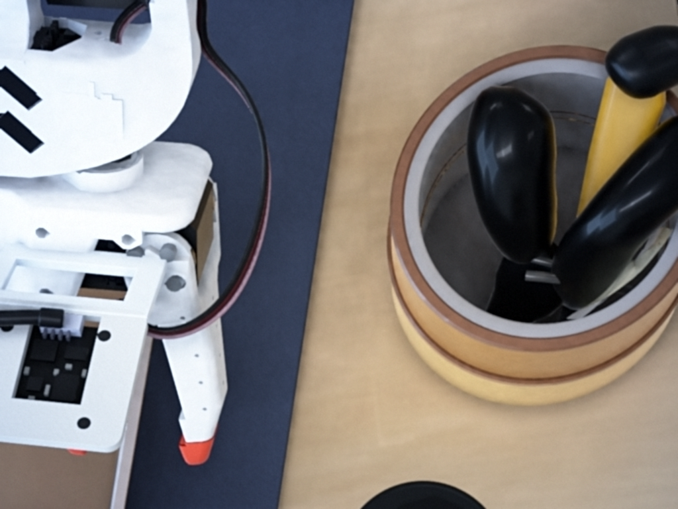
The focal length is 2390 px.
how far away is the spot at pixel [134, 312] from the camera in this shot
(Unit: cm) 66 cm
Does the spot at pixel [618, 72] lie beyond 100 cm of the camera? nope
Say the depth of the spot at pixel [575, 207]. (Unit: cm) 82 cm
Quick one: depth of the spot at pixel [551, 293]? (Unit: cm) 76 cm
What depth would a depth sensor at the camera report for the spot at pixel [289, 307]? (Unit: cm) 81 cm
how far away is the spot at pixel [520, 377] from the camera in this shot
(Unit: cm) 76 cm
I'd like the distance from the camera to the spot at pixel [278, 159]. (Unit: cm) 83 cm
